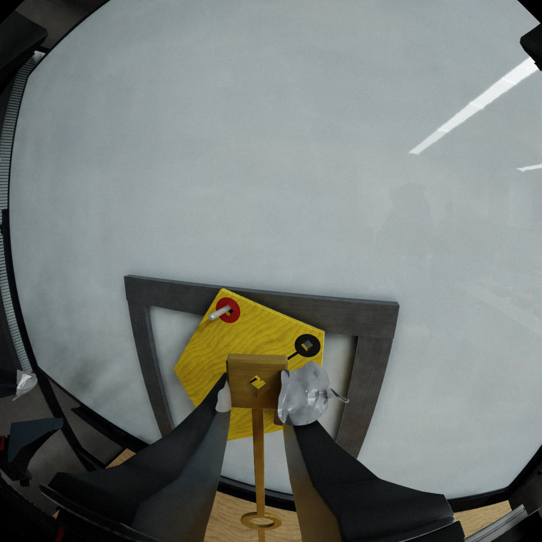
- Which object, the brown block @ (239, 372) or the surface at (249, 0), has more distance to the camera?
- The surface at (249, 0).
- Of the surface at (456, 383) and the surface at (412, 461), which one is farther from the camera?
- The surface at (412, 461).
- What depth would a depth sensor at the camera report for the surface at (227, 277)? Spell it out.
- Twenty-four centimetres.
